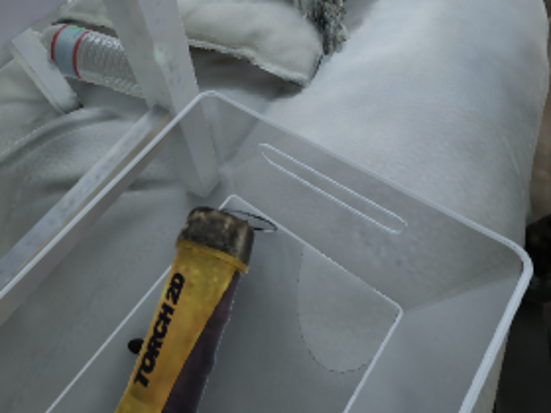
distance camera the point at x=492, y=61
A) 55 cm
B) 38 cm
B)
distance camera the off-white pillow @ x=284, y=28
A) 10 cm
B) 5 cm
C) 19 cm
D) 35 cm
D)
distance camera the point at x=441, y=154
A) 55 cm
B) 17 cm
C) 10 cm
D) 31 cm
D)
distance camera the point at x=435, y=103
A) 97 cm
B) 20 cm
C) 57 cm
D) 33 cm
D)
